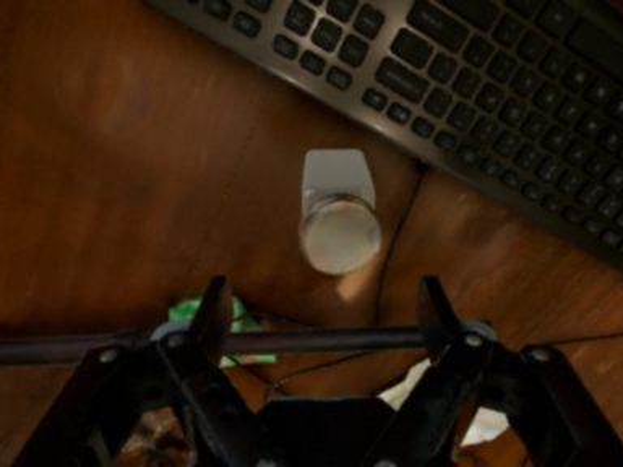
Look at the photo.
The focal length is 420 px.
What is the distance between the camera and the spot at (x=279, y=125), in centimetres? 30.7
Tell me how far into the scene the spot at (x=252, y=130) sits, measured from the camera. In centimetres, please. 30.9
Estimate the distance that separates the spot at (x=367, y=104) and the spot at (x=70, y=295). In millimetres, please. 300
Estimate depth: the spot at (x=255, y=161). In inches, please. 12.6
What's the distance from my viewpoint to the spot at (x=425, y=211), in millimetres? 334
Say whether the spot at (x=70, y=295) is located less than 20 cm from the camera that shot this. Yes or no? No.
